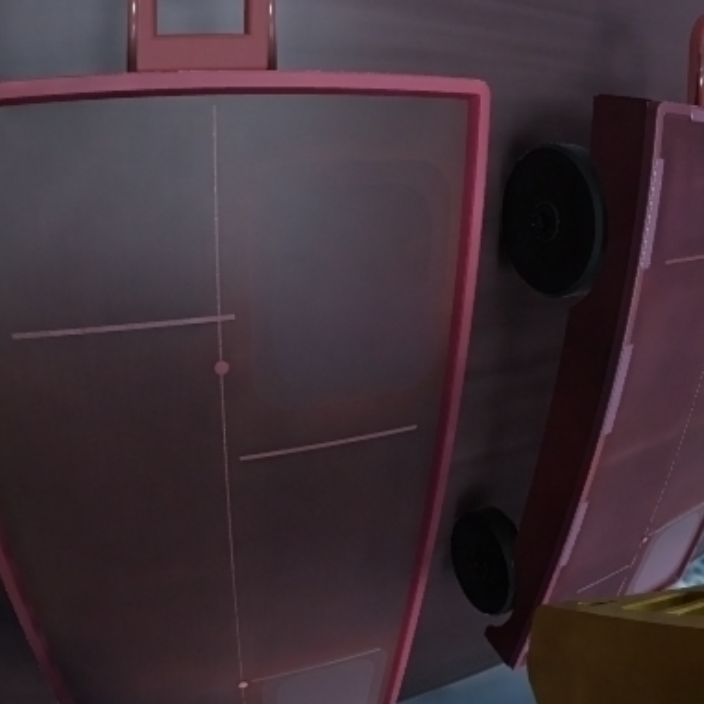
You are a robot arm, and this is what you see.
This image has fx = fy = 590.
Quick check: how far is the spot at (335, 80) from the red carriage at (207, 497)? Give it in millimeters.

60mm or so.

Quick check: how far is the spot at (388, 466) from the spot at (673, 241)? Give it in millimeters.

68mm or so.

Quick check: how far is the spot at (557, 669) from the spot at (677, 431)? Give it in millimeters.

75mm or so.

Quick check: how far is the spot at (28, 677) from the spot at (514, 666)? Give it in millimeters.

142mm or so.

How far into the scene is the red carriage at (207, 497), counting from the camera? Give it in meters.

Its depth is about 0.084m.

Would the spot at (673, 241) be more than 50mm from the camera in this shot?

Yes

